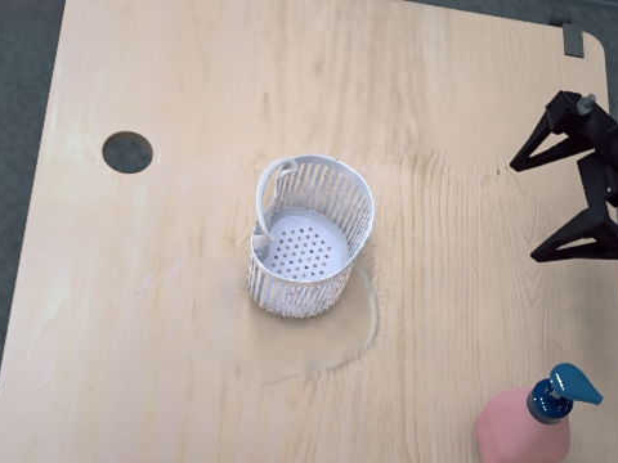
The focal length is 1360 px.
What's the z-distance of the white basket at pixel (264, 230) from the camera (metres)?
1.19 m
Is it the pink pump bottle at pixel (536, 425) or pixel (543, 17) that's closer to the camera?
The pink pump bottle at pixel (536, 425)
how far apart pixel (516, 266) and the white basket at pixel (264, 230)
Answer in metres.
0.31 m
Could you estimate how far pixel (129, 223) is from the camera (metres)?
1.31 m
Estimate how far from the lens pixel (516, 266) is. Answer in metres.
1.37 m
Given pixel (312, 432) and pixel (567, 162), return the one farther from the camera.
Pixel (567, 162)
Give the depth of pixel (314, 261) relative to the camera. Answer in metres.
1.33 m
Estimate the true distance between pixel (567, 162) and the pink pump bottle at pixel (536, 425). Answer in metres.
0.38 m
